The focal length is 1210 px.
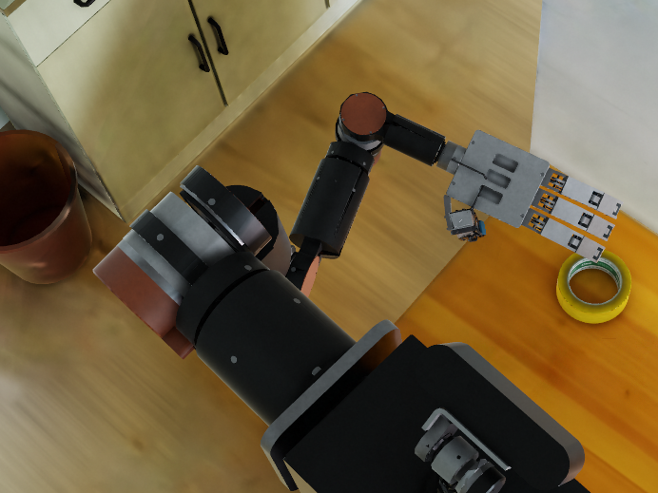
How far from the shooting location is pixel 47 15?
221.0cm

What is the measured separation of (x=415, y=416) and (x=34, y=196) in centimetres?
186.4

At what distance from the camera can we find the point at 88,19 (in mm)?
2307

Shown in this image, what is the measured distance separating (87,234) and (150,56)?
0.47 metres

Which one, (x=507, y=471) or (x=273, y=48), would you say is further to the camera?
(x=273, y=48)

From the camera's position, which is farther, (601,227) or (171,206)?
(601,227)

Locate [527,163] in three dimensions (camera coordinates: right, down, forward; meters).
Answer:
(0.273, -0.114, 1.669)

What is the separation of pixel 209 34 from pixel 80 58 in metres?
0.37

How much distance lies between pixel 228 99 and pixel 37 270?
596 millimetres

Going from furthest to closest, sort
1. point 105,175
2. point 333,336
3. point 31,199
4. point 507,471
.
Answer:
point 31,199
point 105,175
point 333,336
point 507,471

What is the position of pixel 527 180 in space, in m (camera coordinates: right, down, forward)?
(0.274, -0.092, 1.670)

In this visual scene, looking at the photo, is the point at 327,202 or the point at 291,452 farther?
the point at 327,202

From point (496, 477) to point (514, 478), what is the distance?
0.455ft

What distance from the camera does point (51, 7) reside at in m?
2.21

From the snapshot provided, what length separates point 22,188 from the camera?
2.81 m

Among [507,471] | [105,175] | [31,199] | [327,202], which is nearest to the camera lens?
[507,471]

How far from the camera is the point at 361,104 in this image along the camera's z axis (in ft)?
5.62

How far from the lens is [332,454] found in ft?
3.81

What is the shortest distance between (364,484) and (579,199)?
0.69 meters

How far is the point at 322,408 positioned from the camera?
1.24 meters

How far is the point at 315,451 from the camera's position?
116.4cm

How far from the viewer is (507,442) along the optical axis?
0.98 meters

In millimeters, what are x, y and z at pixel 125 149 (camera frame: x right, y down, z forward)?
(-445, -211, 2648)
